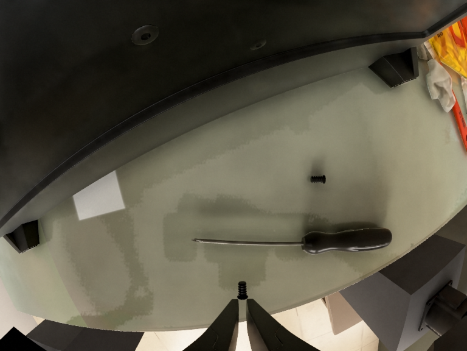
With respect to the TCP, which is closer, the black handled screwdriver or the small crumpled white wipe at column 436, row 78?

Closest is the black handled screwdriver.

